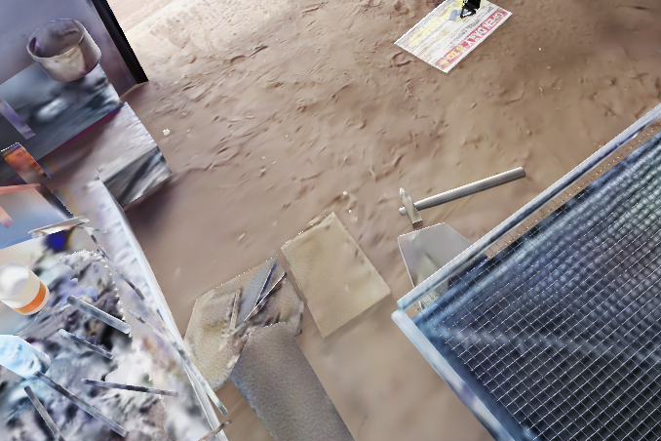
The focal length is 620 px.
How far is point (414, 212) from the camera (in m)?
2.307
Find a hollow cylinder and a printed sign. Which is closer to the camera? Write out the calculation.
Hollow cylinder: pixel (71, 54), depth ≈ 230.4 cm
Printed sign: pixel (438, 49), depth ≈ 275.9 cm
Comparison: 230.4 < 275.9
Closer: hollow cylinder
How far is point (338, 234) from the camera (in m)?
2.349
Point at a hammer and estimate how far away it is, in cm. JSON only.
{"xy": [411, 215], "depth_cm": 230.2}
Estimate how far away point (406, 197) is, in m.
2.346
